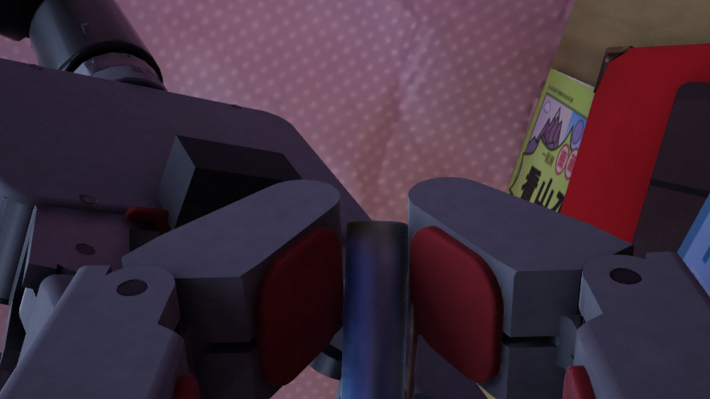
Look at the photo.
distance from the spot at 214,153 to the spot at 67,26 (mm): 178
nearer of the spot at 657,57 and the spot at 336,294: spot at 336,294
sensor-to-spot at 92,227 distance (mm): 267
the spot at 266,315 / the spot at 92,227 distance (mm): 109
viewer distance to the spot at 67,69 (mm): 403
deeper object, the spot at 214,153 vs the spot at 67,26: spot at 67,26
